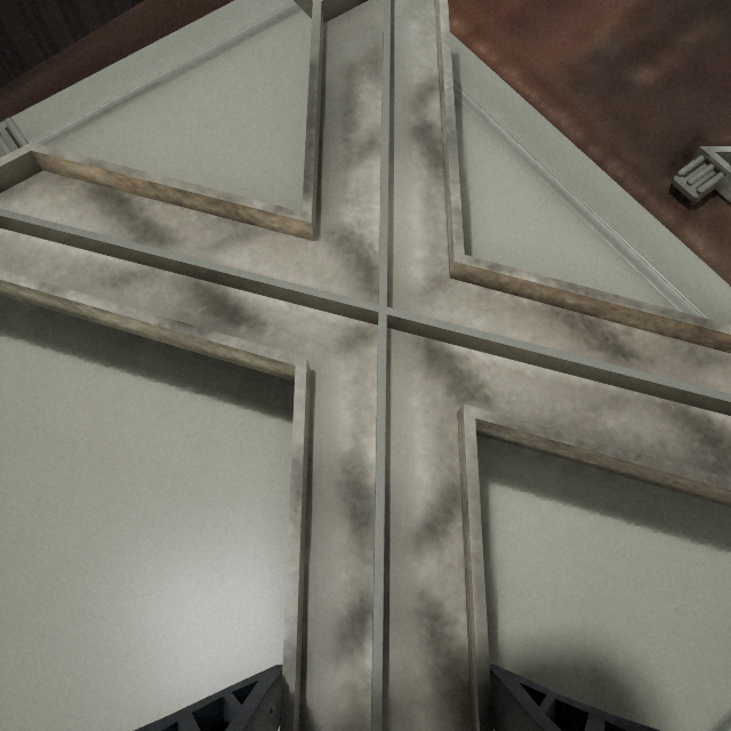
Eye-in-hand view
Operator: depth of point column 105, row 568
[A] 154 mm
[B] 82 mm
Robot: [A] 154 mm
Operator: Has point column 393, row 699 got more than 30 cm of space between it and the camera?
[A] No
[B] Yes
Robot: [A] No
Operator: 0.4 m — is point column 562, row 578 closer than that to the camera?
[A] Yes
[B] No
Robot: [A] Yes
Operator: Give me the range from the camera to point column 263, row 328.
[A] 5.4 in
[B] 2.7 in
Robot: [A] 5.4 in
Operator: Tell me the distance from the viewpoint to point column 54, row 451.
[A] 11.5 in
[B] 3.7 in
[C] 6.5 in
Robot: [C] 6.5 in
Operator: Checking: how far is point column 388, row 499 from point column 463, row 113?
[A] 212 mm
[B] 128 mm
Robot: [B] 128 mm
